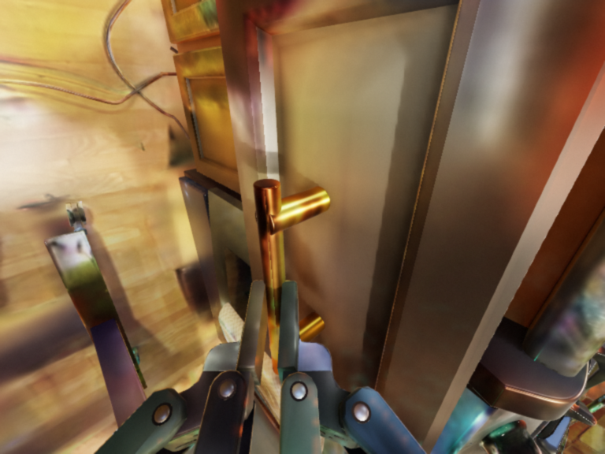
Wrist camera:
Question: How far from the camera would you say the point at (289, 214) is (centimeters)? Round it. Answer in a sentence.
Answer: From the viewpoint of this photo, the point at (289, 214) is 10 cm away.

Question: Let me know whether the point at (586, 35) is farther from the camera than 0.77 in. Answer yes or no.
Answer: Yes

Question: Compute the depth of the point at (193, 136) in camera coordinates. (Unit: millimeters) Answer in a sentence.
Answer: From the lens, the point at (193, 136) is about 668 mm away.

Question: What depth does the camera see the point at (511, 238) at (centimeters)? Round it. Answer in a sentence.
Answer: Relative to the camera, the point at (511, 238) sits at a depth of 7 cm.

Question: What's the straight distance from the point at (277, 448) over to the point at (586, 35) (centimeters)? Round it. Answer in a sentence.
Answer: From the point at (277, 448) to the point at (586, 35) it is 141 cm.

